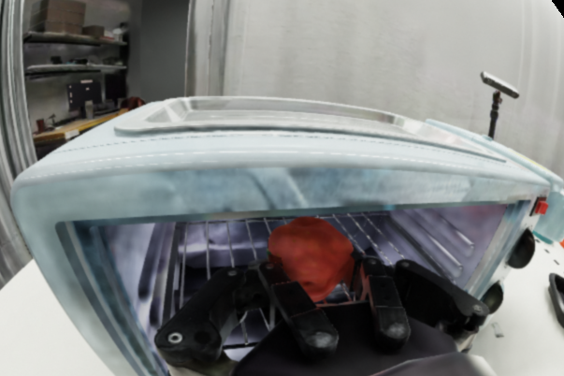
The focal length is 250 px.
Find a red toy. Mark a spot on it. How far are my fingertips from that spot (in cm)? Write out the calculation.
Where the fingertips would meet: at (306, 249), depth ≈ 17.0 cm
Red toy: at (323, 263), depth ≈ 12.9 cm
Forward = object depth − fingertip depth = 12.9 − 17.0 = -4.1 cm
Right of the fingertips ≈ 0.2 cm
Down from the fingertips ≈ 0.2 cm
Distance = √(forward² + right² + down²) = √((-4.1)² + 0.2² + 0.2²) = 4.1 cm
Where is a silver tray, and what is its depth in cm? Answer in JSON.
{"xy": [244, 115], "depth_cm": 16.5}
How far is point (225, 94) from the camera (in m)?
0.964
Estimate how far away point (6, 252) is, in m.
0.913
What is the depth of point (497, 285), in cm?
14.1
